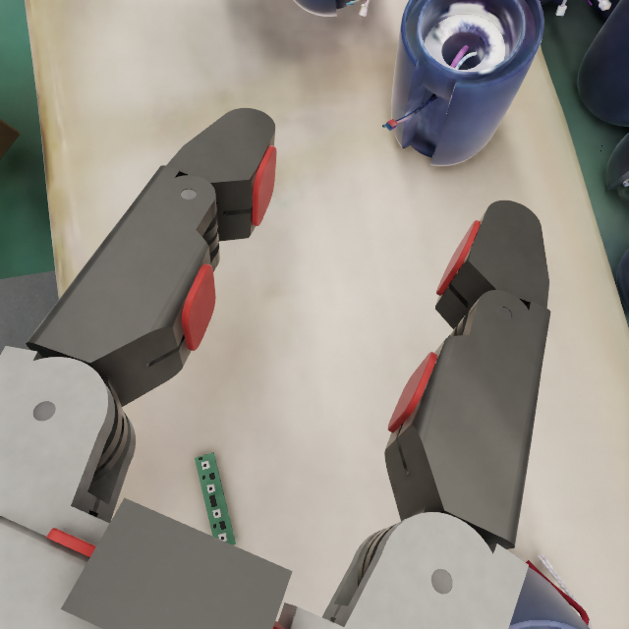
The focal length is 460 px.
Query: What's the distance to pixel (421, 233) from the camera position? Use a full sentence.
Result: Pixel (421, 233) appears at a camera distance of 389mm.
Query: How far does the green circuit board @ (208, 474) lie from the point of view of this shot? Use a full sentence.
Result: The green circuit board @ (208, 474) has a depth from the camera of 374mm.
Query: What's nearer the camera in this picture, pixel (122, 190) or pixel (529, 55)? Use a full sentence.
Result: Out of pixel (122, 190) and pixel (529, 55), closest to the camera is pixel (529, 55).
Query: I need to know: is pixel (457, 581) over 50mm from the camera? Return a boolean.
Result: true
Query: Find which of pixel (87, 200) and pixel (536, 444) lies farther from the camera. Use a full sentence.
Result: As for pixel (87, 200) and pixel (536, 444), the farther away is pixel (87, 200).
